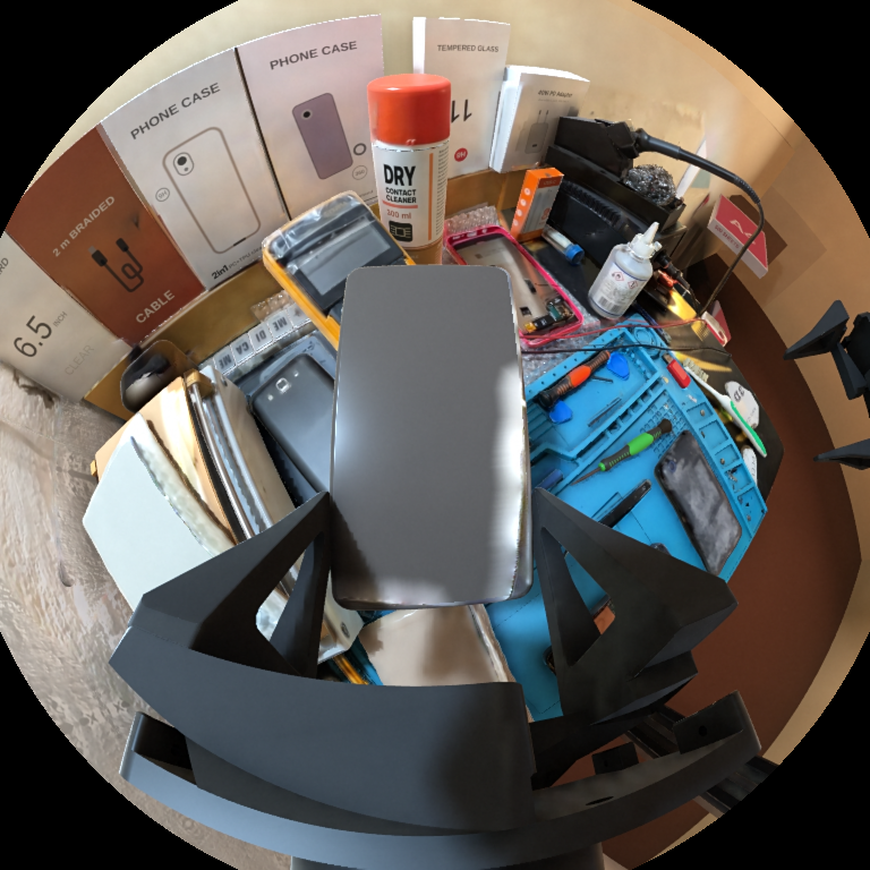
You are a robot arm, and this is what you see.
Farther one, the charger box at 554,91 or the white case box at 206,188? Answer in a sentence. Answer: Between the white case box at 206,188 and the charger box at 554,91, the one that lies farther from the camera is the charger box.
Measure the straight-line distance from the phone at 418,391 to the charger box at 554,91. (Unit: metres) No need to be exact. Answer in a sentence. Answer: In the real scene, the phone at 418,391 and the charger box at 554,91 are separated by 0.36 metres, point to point.
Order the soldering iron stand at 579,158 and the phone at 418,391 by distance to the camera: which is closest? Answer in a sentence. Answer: In the depth comparison of the soldering iron stand at 579,158 and the phone at 418,391, the closer one is the phone.
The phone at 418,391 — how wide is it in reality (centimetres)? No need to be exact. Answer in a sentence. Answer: The breadth of the phone at 418,391 is about 7 centimetres.
